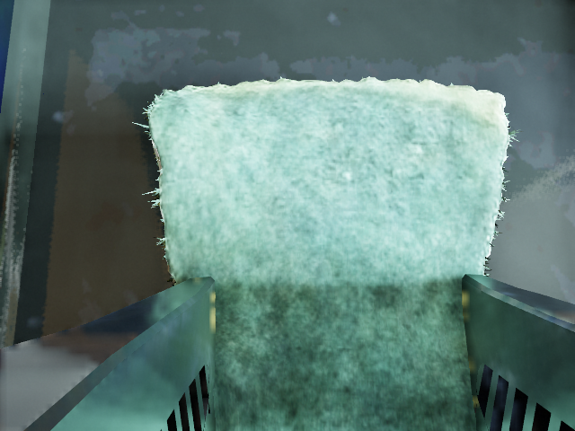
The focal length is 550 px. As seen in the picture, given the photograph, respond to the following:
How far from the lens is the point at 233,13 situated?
137 mm

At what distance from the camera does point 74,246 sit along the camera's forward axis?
4.89 inches

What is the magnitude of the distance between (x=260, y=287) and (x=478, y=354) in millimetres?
32

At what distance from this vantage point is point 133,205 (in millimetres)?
126

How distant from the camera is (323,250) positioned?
0.264 feet

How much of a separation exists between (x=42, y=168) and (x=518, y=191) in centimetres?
11.0

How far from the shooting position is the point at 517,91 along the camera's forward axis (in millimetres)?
131

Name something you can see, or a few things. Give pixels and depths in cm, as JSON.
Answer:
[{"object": "green sponge", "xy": [413, 188], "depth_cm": 8.0}]

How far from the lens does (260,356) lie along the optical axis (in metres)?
0.080

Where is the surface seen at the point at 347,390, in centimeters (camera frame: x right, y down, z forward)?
(0.9, 2.5, 7.8)

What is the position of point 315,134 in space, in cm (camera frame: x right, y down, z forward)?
(0.4, -1.2, 8.0)

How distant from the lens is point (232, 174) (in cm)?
7.9

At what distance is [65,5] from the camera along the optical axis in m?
0.138

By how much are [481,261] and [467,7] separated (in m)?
0.080

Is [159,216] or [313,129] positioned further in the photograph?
[159,216]

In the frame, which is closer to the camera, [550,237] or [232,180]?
[232,180]

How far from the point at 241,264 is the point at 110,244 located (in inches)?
2.16
